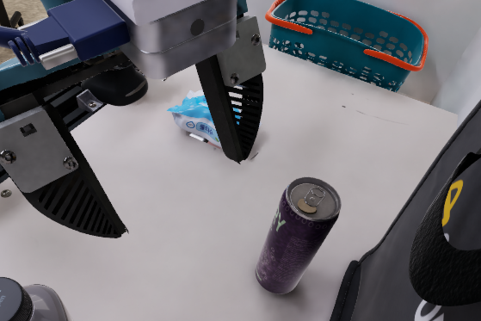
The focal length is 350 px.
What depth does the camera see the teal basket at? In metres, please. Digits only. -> 0.924
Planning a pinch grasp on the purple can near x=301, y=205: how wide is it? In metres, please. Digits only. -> 0.055
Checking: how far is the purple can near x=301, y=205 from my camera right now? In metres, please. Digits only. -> 0.318
